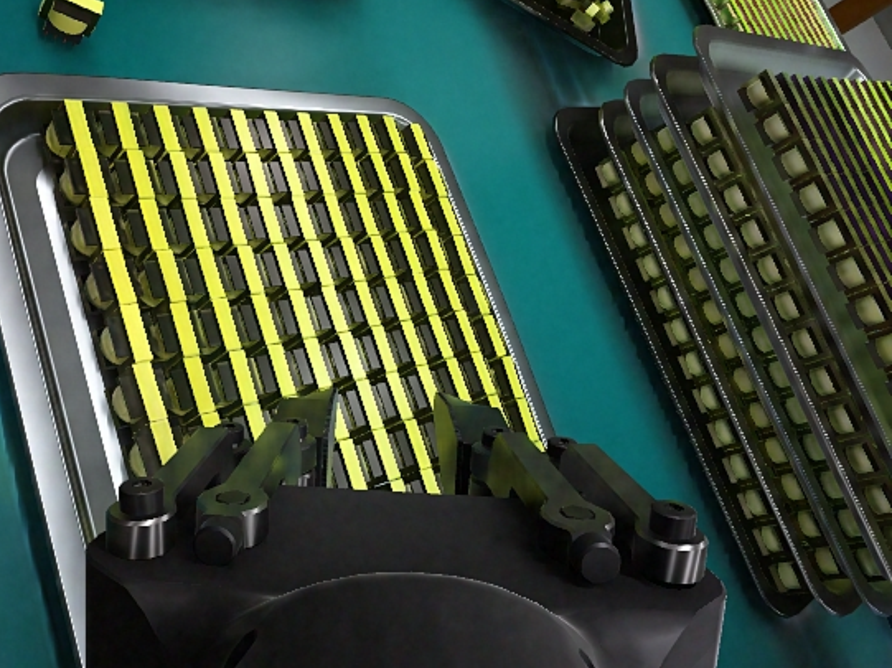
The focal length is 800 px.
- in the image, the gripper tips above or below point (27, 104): below
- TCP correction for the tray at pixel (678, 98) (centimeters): right by 21.2; up by 10.9
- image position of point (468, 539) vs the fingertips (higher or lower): lower
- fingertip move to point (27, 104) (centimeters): left by 15.3; up by 9.1; forward by 12.7
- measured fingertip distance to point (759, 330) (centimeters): 38.4
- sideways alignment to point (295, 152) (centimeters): left by 4.4
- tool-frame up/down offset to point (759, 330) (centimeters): down by 4.4
